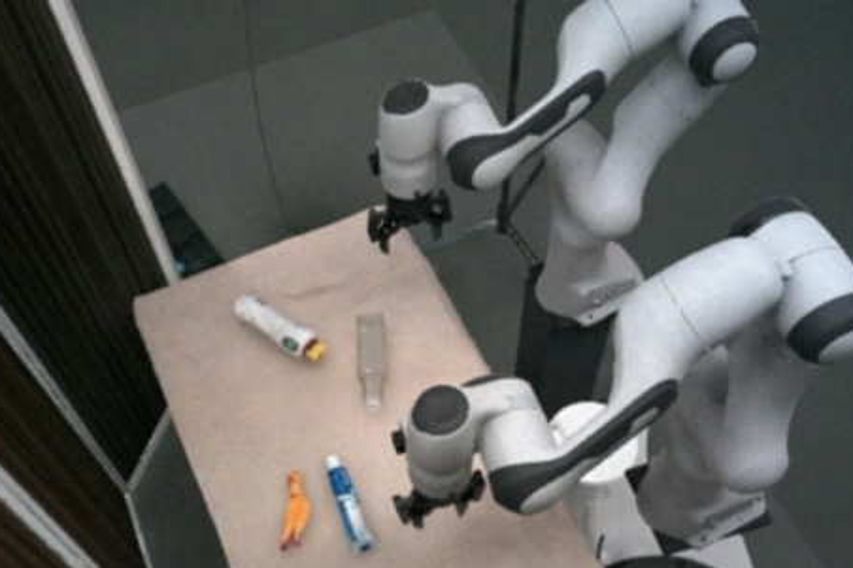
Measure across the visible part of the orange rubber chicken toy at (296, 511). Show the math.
True span ≈ 13.2 cm
Edge pixels: (293, 544), (300, 477)
Span in pixels = √((300 − 293)² + (544 − 477)²) = 67 px
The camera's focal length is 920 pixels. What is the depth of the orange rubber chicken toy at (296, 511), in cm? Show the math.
Distance from the camera = focal length × true span ÷ span in pixels = 920 × 13.2 ÷ 67 = 181.3 cm
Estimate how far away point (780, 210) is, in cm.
109.6
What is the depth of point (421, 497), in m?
1.280
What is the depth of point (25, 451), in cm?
157.4
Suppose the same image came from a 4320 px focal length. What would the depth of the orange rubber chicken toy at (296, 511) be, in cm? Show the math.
Distance from the camera = focal length × true span ÷ span in pixels = 4320 × 13.2 ÷ 67 = 851.1 cm
